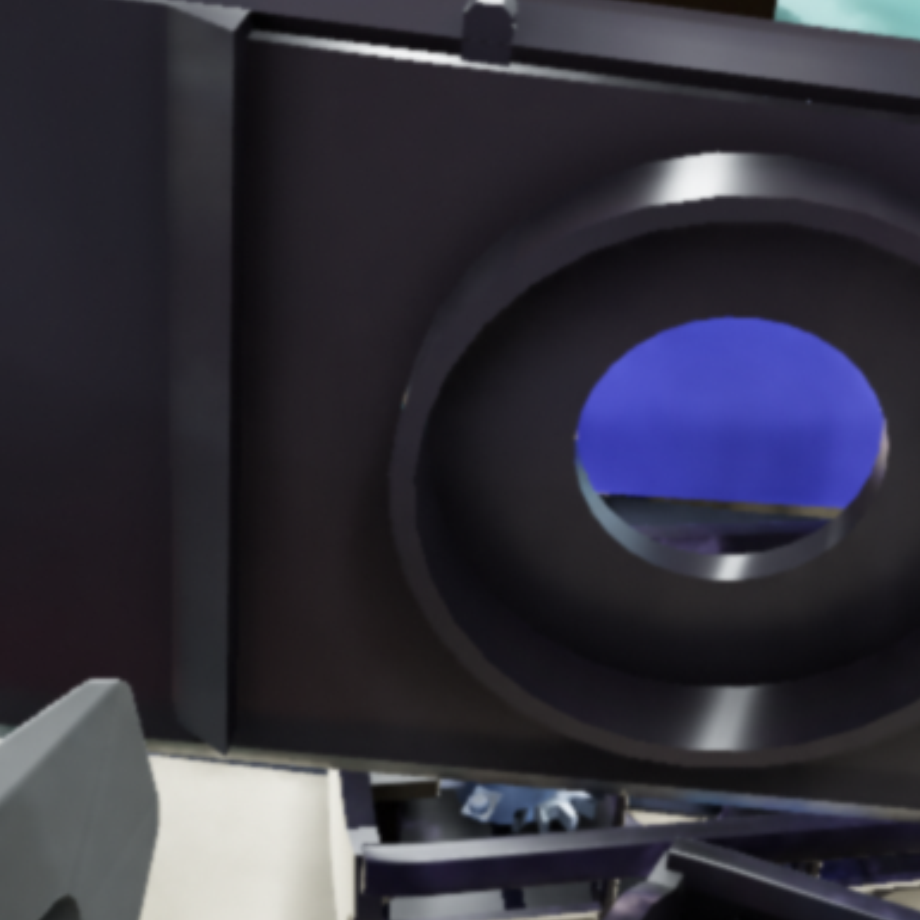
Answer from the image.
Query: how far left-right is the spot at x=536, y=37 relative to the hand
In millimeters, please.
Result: left 16
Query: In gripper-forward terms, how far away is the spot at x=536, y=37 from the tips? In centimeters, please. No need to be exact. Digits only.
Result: 4
